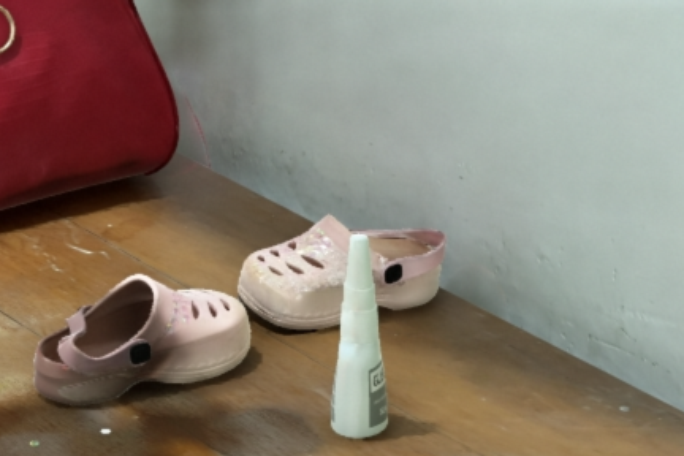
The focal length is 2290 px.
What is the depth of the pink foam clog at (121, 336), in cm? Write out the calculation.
Physical size ~ 14.8 cm
Edge pixels: (34, 356), (245, 310)
Size in the image = sqrt((245 - 34)**2 + (356 - 310)**2) = 216 px
Distance from the camera = focal length * physical size / size in the image = 2290 * 14.8 / 216 = 156.9 cm
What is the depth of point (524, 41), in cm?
157.5
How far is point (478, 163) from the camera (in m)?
1.646
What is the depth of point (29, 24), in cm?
166.6
